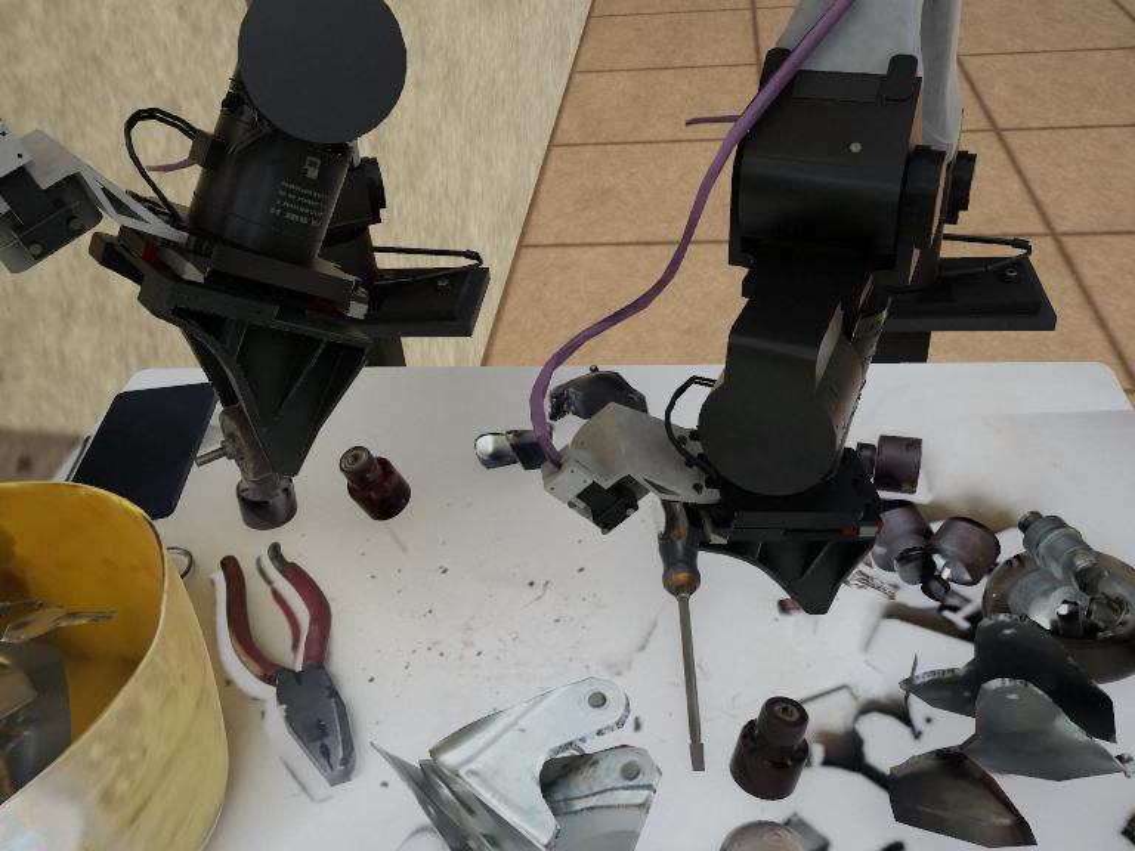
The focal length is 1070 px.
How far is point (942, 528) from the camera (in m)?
0.611
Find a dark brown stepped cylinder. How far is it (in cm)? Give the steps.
Position in the image: (757, 767)
Endpoints: (753, 796), (792, 699)
Apparent span = √((792 - 753)² + (796 - 699)²) = 105 px
Actual span ≈ 5.0 cm
Depth = focal length · actual span / apparent span = 1070 · 5.0 / 105 = 51.0 cm
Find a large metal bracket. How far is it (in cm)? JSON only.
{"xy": [509, 800], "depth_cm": 43.7}
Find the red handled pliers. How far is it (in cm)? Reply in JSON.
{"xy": [303, 720], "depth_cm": 56.6}
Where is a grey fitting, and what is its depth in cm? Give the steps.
Position in the image: (1048, 541)
Endpoints: (1025, 514), (1101, 590)
Apparent span = √((1101 - 1025)² + (590 - 514)²) = 107 px
Actual span ≈ 6.0 cm
Depth = focal length · actual span / apparent span = 1070 · 6.0 / 107 = 60.0 cm
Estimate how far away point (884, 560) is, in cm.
62.5
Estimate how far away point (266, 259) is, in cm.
43.8
